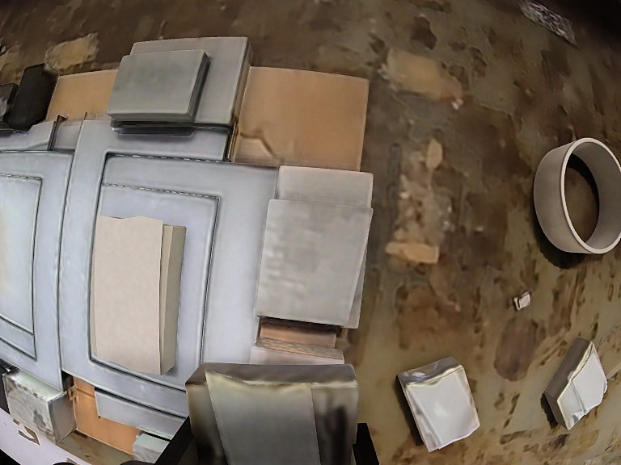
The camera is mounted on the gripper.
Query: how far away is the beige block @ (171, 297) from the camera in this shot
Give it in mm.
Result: about 154 mm
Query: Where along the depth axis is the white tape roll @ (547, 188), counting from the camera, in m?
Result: about 0.174 m
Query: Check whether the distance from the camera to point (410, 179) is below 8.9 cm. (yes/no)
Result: no
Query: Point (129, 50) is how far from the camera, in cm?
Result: about 20.0 cm
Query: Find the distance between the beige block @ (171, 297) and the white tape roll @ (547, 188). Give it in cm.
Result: about 24.0 cm
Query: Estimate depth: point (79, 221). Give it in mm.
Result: about 168 mm
